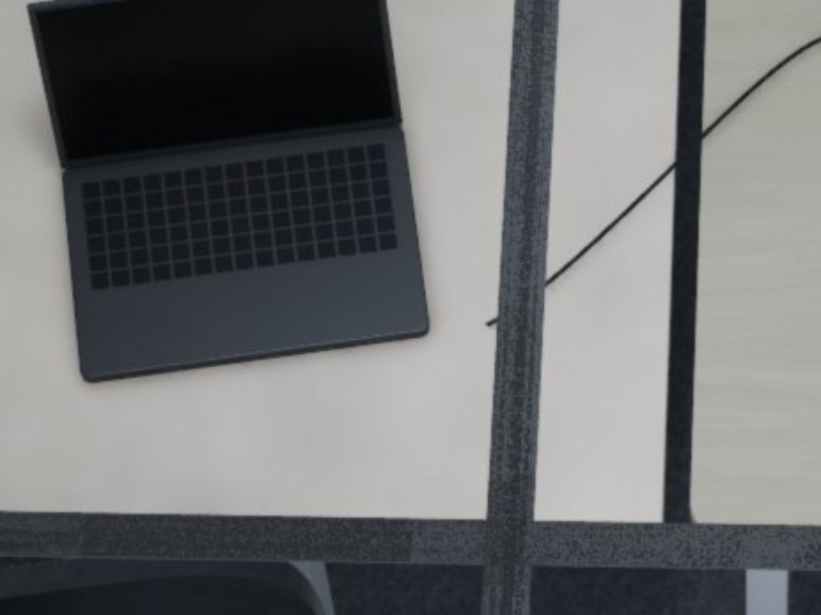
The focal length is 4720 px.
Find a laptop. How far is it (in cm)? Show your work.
Pixel: (279, 108)
Edges: (64, 192), (405, 147)
Apparent size = √((405 - 64)² + (192 - 147)²) = 344 px
Physical size ≈ 31.9 cm
Depth = focal length · physical size / apparent size = 4720 · 31.9 / 344 = 437.7 cm
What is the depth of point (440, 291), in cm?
436.8
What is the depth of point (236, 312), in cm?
433.5
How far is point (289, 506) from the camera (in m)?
4.257
